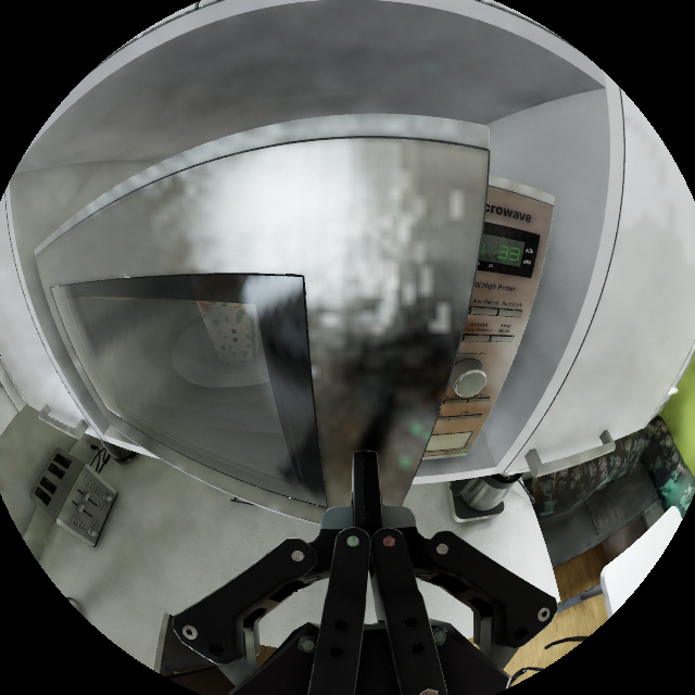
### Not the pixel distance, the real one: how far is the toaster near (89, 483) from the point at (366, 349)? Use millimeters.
1017

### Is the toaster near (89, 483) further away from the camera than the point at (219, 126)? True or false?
True.

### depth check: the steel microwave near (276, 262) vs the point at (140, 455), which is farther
point at (140, 455)

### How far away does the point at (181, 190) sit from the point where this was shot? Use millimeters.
66

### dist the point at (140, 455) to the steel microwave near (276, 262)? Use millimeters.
1136

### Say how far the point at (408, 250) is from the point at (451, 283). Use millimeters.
15

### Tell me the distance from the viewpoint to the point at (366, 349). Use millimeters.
83

